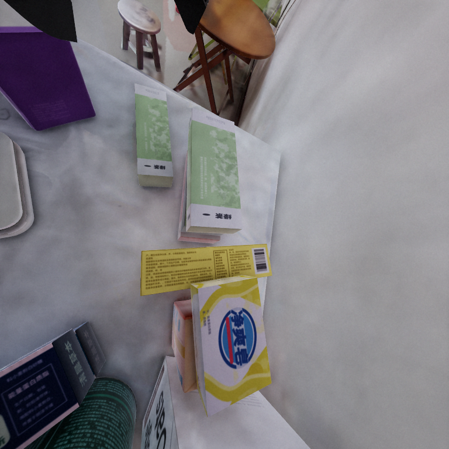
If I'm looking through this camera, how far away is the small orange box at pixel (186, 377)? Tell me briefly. The small orange box at pixel (186, 377) sits about 15.2 centimeters away.
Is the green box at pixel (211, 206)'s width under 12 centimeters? yes
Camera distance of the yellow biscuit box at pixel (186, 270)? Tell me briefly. Maybe 17.1 centimeters.
